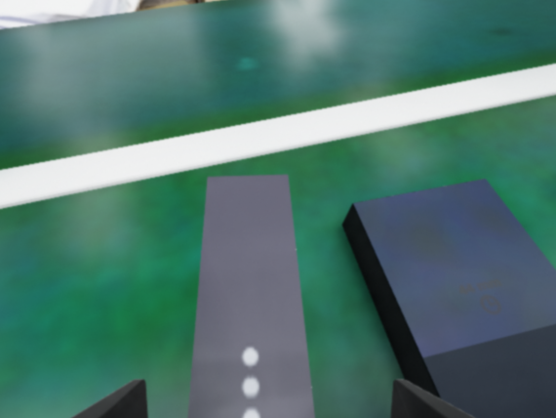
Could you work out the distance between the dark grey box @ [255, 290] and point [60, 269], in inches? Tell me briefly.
Around 7.5in, point to point.
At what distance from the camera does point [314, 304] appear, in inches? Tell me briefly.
8.3in, roughly.
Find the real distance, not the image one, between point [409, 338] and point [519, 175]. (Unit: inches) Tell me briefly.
They're about 8.1in apart.
